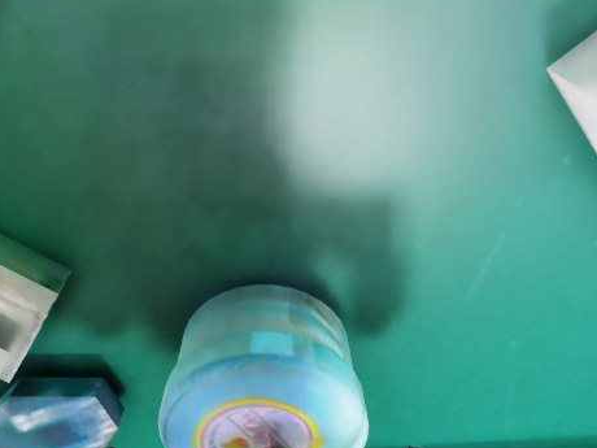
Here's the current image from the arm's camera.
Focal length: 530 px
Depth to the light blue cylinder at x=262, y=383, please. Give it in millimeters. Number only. 119
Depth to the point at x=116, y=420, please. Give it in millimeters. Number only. 156
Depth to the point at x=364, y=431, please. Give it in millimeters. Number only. 130
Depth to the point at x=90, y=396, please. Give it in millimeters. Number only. 150
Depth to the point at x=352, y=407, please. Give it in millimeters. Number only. 125
